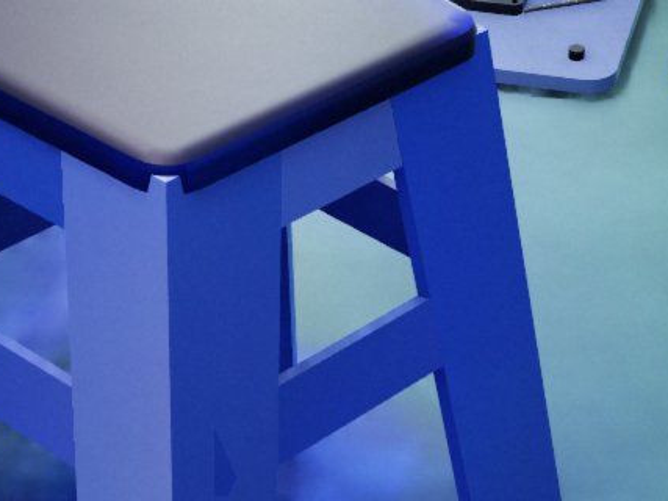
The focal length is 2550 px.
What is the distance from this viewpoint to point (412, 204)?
164.4 centimetres

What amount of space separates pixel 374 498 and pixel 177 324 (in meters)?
0.45

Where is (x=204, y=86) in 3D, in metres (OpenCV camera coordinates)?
(-0.079, -0.100, 1.555)

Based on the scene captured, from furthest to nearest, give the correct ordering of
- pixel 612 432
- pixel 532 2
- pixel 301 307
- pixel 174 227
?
1. pixel 532 2
2. pixel 301 307
3. pixel 612 432
4. pixel 174 227

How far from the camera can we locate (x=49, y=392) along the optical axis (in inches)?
64.10

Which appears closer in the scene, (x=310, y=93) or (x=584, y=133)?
(x=310, y=93)

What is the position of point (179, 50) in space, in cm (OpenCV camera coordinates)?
(-9.7, -12.5, 159.3)

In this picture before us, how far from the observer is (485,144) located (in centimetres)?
167.6

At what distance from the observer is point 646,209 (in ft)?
7.49

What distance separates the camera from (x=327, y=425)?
1.66m

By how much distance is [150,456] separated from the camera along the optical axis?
5.161 feet

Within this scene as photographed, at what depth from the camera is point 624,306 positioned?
7.066ft

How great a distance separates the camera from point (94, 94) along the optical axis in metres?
1.55

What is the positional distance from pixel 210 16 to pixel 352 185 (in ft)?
0.48

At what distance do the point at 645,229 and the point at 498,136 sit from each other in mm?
598

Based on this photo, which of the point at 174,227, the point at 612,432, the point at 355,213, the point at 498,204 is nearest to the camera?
the point at 174,227

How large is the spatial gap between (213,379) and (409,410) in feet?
1.60

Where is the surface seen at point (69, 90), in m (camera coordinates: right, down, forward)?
(-0.161, -0.098, 1.552)

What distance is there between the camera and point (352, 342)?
165.0 cm

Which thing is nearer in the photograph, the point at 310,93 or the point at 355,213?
the point at 310,93

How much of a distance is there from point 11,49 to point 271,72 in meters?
0.17

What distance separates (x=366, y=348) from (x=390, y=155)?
13.4 cm

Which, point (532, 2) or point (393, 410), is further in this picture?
point (532, 2)
